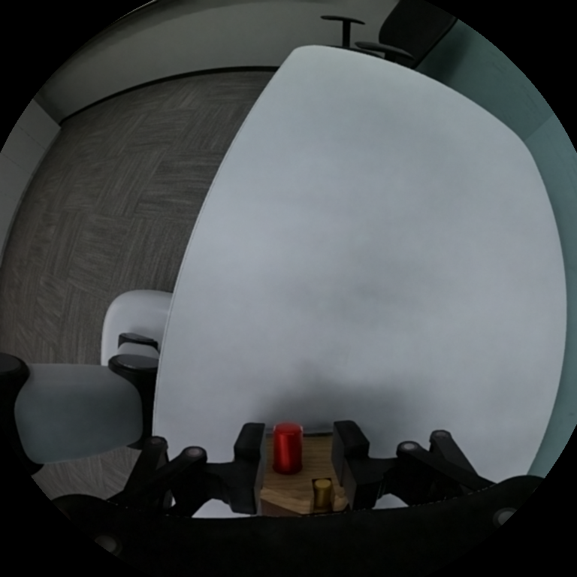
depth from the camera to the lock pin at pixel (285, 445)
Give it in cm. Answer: 10 centimetres
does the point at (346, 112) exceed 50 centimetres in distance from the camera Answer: no
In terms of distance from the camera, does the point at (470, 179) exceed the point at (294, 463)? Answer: yes
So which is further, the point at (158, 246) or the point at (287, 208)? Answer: the point at (158, 246)
